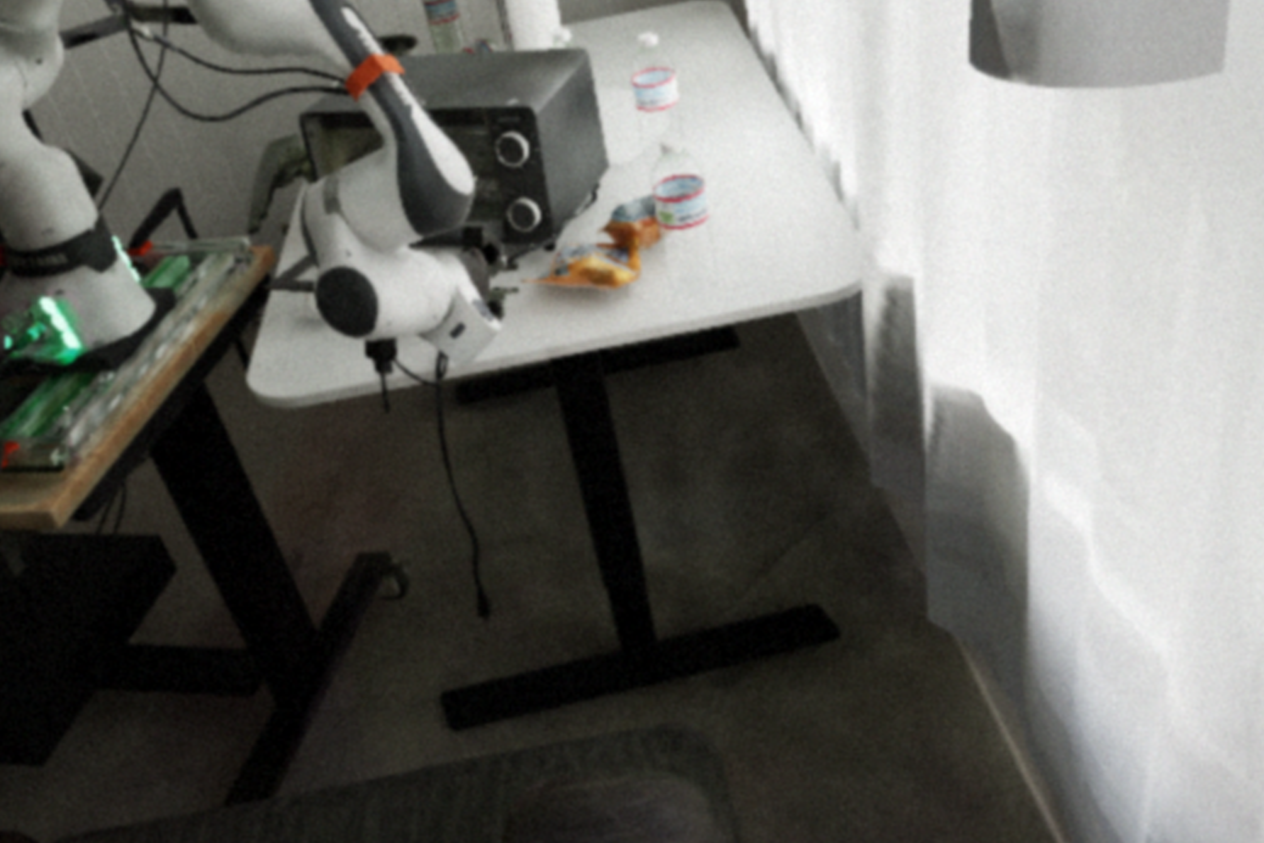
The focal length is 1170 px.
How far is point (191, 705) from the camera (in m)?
2.065
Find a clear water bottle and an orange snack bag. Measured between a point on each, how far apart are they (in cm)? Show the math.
Clear water bottle: pixel (680, 235), depth ≈ 138.1 cm
Orange snack bag: pixel (588, 266), depth ≈ 145.4 cm
Offset in the image plane ≈ 11.4 cm
Depth offset = 145.4 − 138.1 = 7.3 cm
Total distance = √(offset in the image plane² + depth offset²) = √(11.4² + 7.3²) = 13.5 cm
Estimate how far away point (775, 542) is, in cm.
214.9
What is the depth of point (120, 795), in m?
1.928
